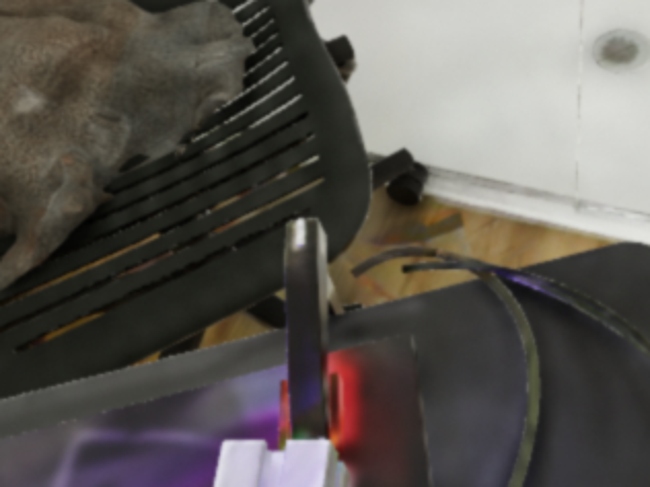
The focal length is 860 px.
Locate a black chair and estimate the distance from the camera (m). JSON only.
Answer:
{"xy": [134, 307], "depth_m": 0.768}

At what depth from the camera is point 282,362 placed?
421 mm

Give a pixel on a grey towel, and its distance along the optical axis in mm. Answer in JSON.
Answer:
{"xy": [99, 134], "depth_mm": 856}

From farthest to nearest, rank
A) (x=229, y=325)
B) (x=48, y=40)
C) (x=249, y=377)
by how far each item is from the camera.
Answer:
(x=229, y=325) > (x=48, y=40) > (x=249, y=377)

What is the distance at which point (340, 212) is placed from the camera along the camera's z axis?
0.77 metres

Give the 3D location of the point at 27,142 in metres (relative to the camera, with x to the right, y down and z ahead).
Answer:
(-0.253, -0.093, 0.801)

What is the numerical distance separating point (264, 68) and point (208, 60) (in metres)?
0.06

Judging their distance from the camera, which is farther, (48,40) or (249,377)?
(48,40)

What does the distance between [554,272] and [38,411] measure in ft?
0.81

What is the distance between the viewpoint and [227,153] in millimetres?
833

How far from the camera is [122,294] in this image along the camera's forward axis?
0.78 m

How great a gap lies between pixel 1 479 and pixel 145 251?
0.40m

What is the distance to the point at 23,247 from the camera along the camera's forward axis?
803 millimetres

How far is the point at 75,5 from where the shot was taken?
3.057 ft

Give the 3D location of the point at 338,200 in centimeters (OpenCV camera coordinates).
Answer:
(1.4, -4.0, 77.5)

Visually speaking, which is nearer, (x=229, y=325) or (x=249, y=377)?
(x=249, y=377)

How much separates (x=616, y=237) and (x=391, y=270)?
0.33m

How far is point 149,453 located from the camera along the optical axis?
390 mm

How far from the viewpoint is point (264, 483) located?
338 mm
